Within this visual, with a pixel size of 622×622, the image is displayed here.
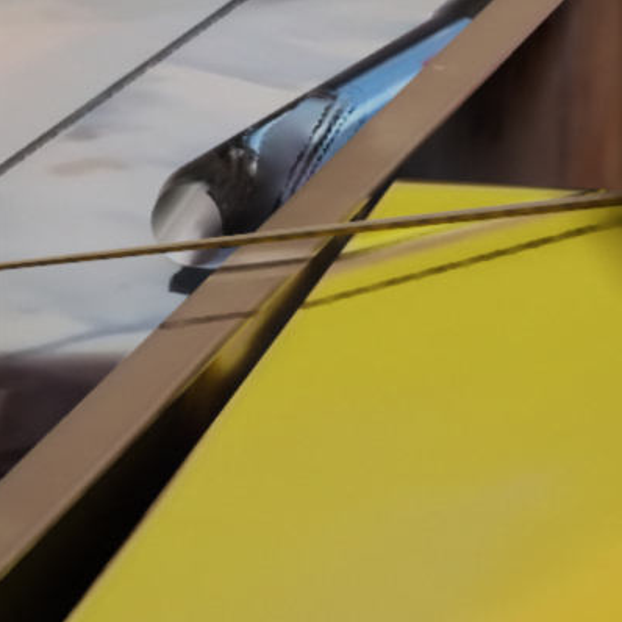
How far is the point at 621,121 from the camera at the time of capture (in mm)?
680

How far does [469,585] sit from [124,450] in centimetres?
5.0

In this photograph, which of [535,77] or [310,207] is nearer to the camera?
[310,207]

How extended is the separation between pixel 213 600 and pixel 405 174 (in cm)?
11.3

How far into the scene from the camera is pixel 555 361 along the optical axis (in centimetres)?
53.7

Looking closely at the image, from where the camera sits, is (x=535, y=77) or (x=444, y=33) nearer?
(x=535, y=77)

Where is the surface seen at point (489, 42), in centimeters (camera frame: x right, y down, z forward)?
(2.5, -3.7, 63.5)

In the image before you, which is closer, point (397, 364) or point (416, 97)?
point (397, 364)

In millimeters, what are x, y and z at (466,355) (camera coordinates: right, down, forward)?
(18, 5, 542)

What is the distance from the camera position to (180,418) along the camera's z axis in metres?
0.538

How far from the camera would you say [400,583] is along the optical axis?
19.60 inches

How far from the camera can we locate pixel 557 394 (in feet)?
1.740

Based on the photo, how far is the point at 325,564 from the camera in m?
0.503

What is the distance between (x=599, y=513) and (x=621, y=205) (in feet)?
0.233

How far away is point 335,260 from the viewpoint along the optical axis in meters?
0.568

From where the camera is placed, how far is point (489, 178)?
0.630 m

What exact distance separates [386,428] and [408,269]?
40 mm

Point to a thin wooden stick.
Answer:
(560, 207)
